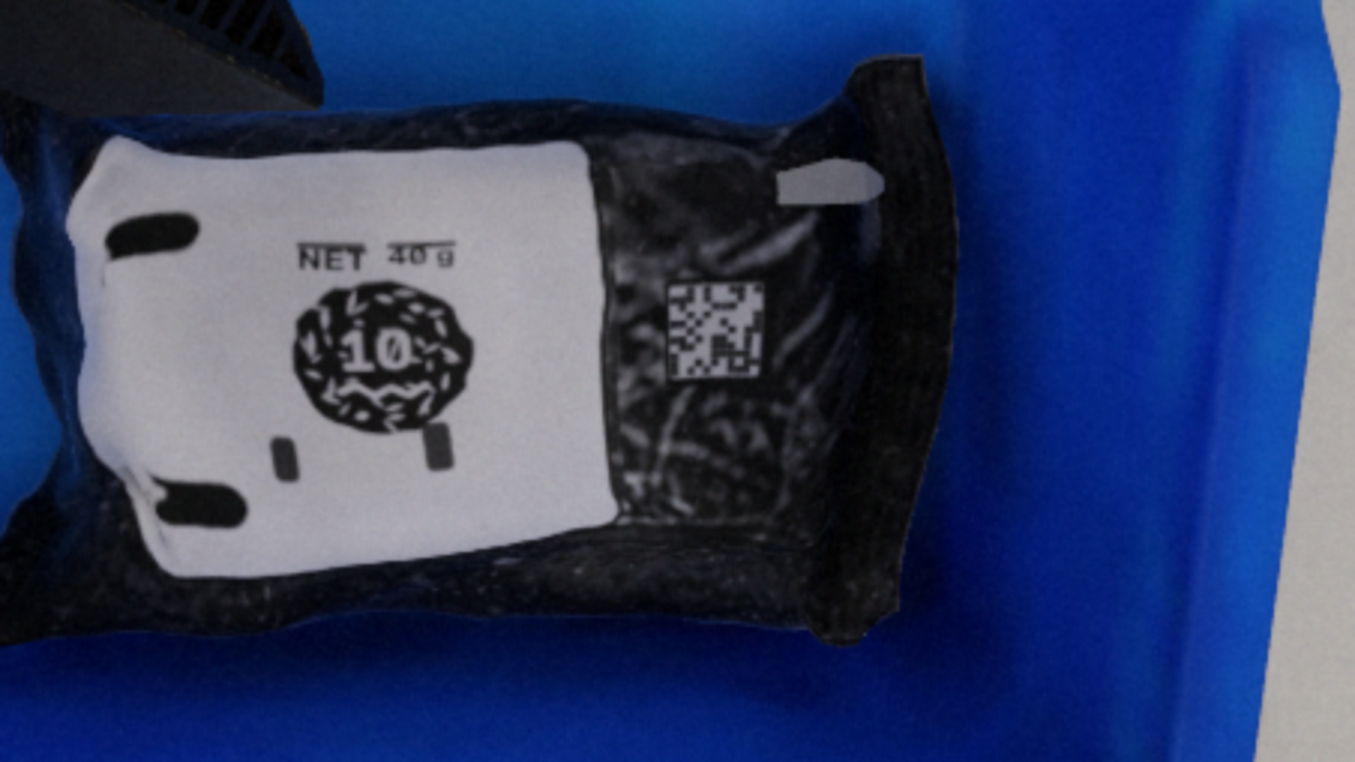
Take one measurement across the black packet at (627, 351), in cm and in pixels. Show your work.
True span ≈ 12.3 cm
Edges: (32, 351), (953, 351)
Span in pixels = 953 - 32 = 921 px
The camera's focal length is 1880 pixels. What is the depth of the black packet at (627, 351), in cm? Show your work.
Depth = focal length * true span / span in pixels = 1880 * 12.3 / 921 = 25.1 cm
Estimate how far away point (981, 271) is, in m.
0.273
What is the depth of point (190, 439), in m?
0.235
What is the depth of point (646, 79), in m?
0.269
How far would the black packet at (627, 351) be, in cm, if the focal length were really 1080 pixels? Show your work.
Depth = focal length * true span / span in pixels = 1080 * 12.3 / 921 = 14.4 cm
